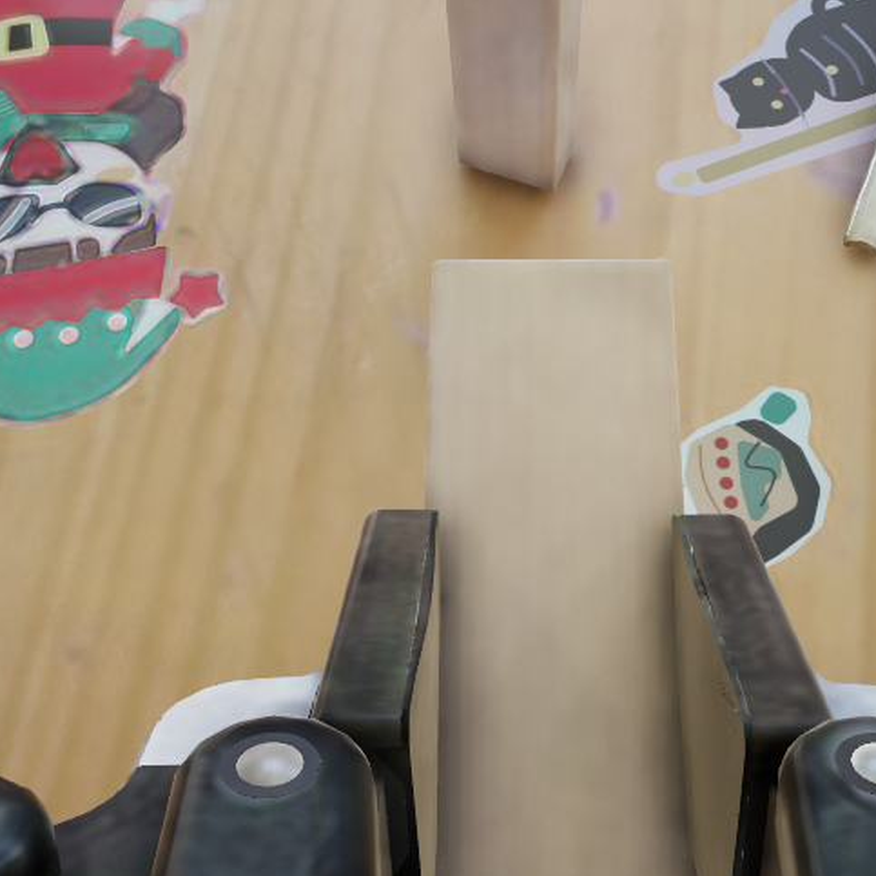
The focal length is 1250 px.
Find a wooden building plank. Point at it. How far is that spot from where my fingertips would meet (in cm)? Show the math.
Where the fingertips would meet: at (550, 603), depth ≈ 12.1 cm
Wooden building plank: at (501, 62), depth ≈ 26.3 cm
Forward = object depth - fingertip depth = 26.3 - 12.1 = 14.2 cm
Right of the fingertips ≈ -0.5 cm
Down from the fingertips ≈ -9.4 cm
Total distance = √(forward² + right² + down²) = √(14.2² + (-0.5)² + (-9.4)²) = 17.0 cm
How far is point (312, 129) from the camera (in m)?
0.306
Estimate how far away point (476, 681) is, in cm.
11.2
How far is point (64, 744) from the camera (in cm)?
24.4
